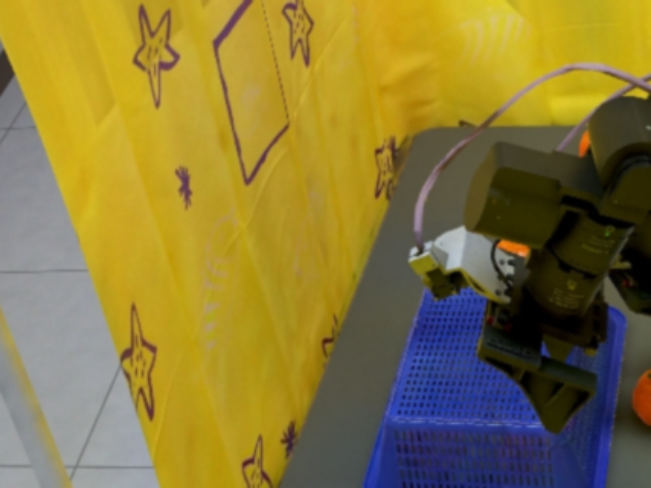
<question>Taking pixel <517, 330> as the closer one, how much farther is pixel <439, 179>?
A: 326 centimetres B: 90 centimetres C: 171 centimetres</question>
<answer>B: 90 centimetres</answer>
<question>Please tell me the depth of the blue plastic basket at pixel <584, 456> as seen from the camera.
A: 90 centimetres B: 163 centimetres</question>
<answer>B: 163 centimetres</answer>
<question>Which is farther from the spot the photo was taken from, pixel <615, 313> or pixel <70, 397>?
A: pixel <70, 397> B: pixel <615, 313></question>
<answer>A: pixel <70, 397></answer>
<question>i need the depth for pixel <72, 417>
A: 627 centimetres B: 1290 centimetres C: 148 centimetres D: 305 centimetres</question>
<answer>D: 305 centimetres</answer>
<question>Depth-wise, which is further back, pixel <352, 369> or pixel <67, 383>?
A: pixel <352, 369> B: pixel <67, 383></question>
<answer>B: pixel <67, 383></answer>
